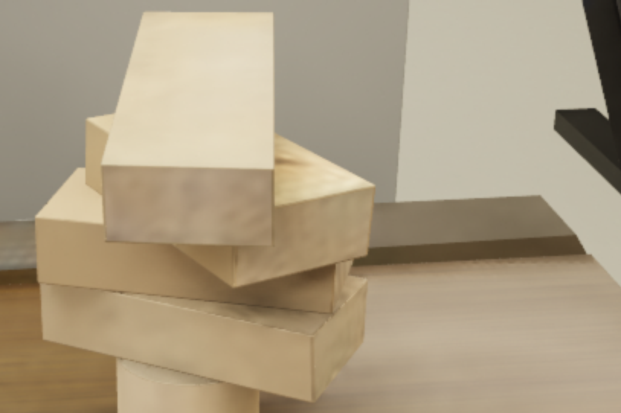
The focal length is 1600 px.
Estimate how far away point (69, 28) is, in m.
2.00
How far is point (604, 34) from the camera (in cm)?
43.4
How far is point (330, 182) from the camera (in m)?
0.29
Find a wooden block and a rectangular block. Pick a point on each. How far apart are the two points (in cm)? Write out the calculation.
Wooden block: at (260, 332), depth ≈ 30.8 cm
Rectangular block: at (194, 104), depth ≈ 28.9 cm
Gap in the image plane ≈ 4.3 cm
Depth gap = 30.8 - 28.9 = 1.9 cm
Straight-line distance = √(gap in the image plane² + depth gap²) = √(4.3² + 1.9²) = 4.7 cm
